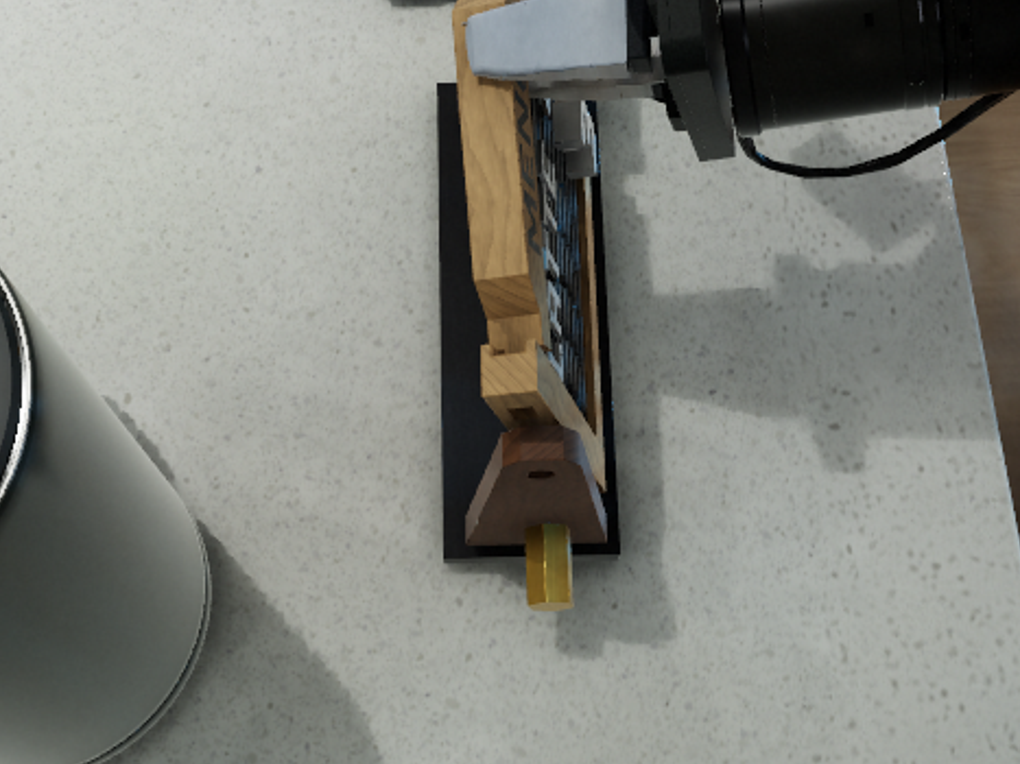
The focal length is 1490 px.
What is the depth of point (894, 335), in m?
0.632
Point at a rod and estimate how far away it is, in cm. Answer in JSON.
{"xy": [551, 570], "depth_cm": 55.3}
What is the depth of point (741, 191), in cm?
65.3
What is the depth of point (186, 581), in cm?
54.0
